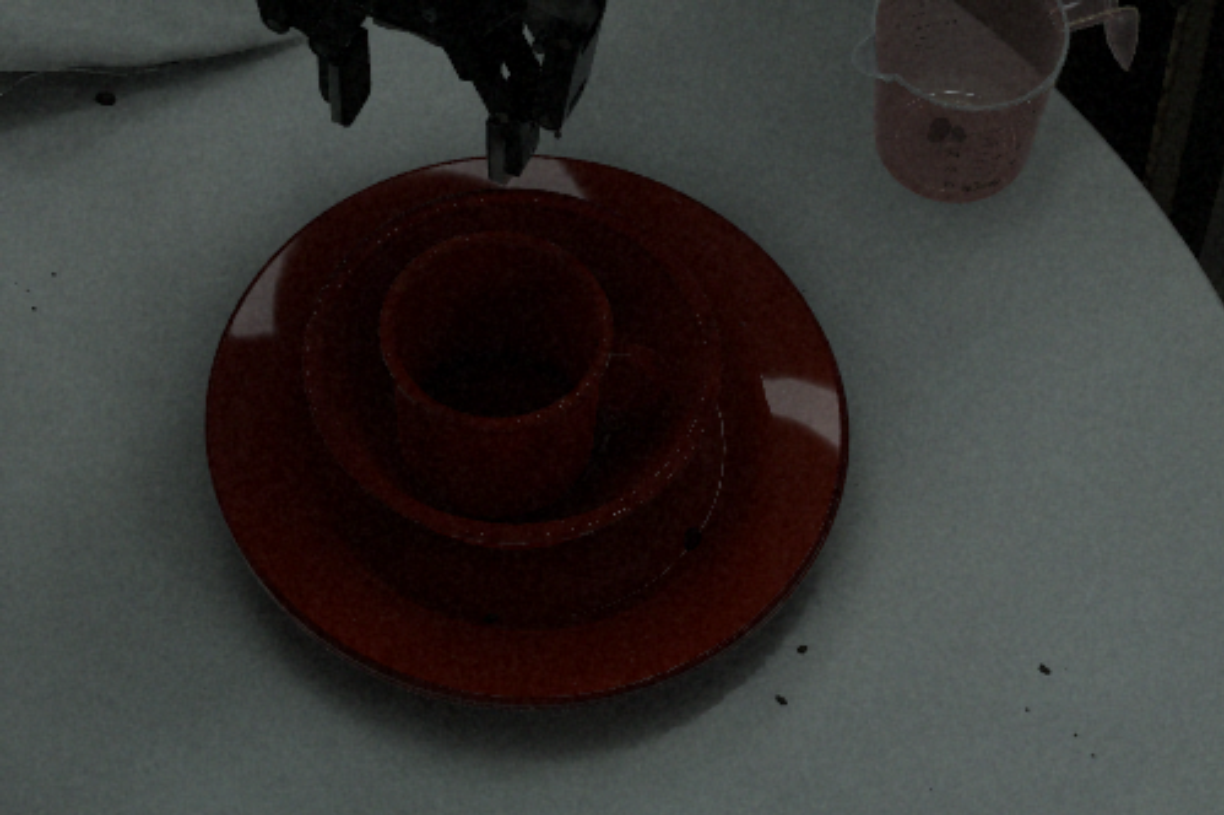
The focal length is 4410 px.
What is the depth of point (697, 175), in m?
1.89
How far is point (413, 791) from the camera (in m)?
1.75
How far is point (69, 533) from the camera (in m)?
1.79
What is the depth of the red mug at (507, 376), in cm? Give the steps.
Actual size: about 11.1 cm
Edges: (417, 258), (581, 473)
Size in pixels = sqrt((581 - 417)^2 + (473 - 258)^2) = 270 px
Distance from the camera = focal length * actual size / size in pixels = 4410 * 11.1 / 270 = 181.3 cm
